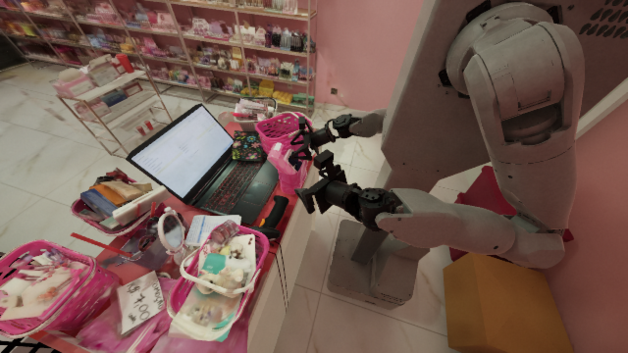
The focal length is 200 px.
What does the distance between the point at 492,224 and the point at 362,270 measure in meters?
1.10

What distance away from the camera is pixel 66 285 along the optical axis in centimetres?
48.7

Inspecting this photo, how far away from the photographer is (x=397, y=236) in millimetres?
387

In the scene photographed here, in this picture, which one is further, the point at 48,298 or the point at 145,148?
the point at 145,148

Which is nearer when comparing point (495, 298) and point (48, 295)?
point (48, 295)

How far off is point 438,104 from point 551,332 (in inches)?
59.30

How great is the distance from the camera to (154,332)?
0.51 metres

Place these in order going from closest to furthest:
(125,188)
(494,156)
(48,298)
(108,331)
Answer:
(494,156) → (48,298) → (108,331) → (125,188)

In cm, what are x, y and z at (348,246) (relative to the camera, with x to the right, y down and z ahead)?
(25.5, 51.3, 148.8)

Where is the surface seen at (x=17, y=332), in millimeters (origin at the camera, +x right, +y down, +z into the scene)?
(-601, 317, 412)

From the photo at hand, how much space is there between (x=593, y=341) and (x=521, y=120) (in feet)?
5.01

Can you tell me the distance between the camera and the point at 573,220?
1.22 metres

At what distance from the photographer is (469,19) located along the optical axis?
1.267 feet

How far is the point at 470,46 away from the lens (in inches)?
14.51

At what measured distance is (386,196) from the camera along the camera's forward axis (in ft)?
1.26

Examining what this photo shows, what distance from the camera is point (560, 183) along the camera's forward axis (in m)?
0.36

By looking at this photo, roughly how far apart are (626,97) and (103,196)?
2399 millimetres
